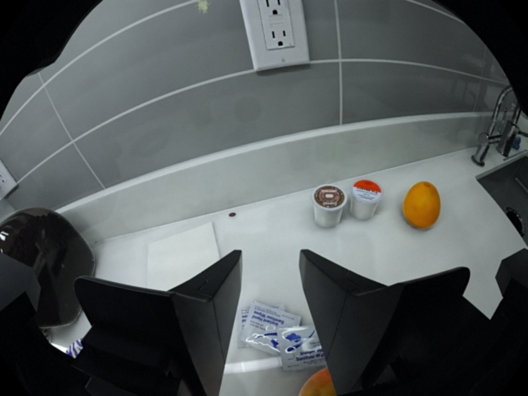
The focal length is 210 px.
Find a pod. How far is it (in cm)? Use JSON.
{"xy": [326, 194], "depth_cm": 27.2}
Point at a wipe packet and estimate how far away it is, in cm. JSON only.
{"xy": [256, 324], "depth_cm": 21.1}
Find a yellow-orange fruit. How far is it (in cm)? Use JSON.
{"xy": [417, 214], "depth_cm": 23.6}
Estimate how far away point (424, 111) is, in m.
0.292
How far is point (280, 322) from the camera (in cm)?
20.8
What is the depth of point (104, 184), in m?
0.284
